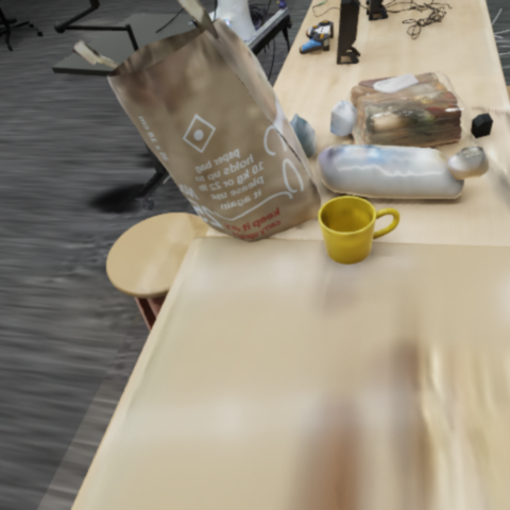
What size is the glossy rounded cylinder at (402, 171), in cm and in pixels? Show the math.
True span ≈ 29.7 cm
Opposite edges: (318, 170), (484, 173)
Span in pixels = √((484 - 318)² + (173 - 170)²) = 166 px
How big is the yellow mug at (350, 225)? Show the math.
True span ≈ 10.7 cm
Opposite edges: (326, 250), (371, 204)
Span in pixels = √((371 - 326)² + (250 - 204)²) = 64 px
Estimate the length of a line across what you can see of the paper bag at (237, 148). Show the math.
True span ≈ 38.3 cm
Opposite edges: (155, 41), (296, 226)
Span in pixels = √((296 - 155)² + (226 - 41)²) = 233 px
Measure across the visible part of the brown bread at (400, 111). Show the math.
True span ≈ 28.0 cm
Opposite edges: (330, 116), (467, 107)
Span in pixels = √((467 - 330)² + (116 - 107)²) = 137 px
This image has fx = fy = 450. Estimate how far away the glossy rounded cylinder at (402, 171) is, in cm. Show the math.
Distance = focal length · true span / span in pixels = 450 · 29.7 / 166 = 80.5 cm
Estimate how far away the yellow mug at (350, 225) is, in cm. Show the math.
Distance = focal length · true span / span in pixels = 450 · 10.7 / 64 = 75.2 cm
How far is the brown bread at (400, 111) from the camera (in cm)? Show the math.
Distance = focal length · true span / span in pixels = 450 · 28.0 / 137 = 92.0 cm
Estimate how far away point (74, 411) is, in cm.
173.2
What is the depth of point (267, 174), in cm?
74.0
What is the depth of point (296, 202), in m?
0.802
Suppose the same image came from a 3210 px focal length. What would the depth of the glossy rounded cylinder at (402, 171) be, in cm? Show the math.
Distance = focal length · true span / span in pixels = 3210 · 29.7 / 166 = 574.3 cm
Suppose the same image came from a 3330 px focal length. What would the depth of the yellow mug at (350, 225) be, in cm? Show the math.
Distance = focal length · true span / span in pixels = 3330 · 10.7 / 64 = 556.7 cm
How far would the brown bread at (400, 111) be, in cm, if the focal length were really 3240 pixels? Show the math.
Distance = focal length · true span / span in pixels = 3240 · 28.0 / 137 = 662.2 cm
